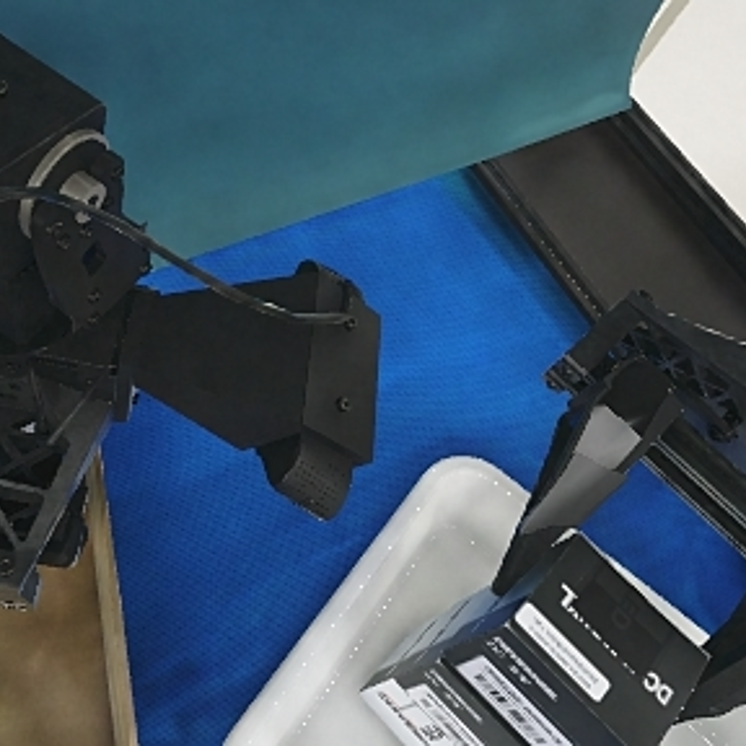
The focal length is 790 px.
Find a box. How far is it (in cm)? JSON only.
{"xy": [571, 659], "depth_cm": 25.3}
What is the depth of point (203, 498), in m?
0.431
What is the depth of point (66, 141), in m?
0.167
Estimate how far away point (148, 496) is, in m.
0.425
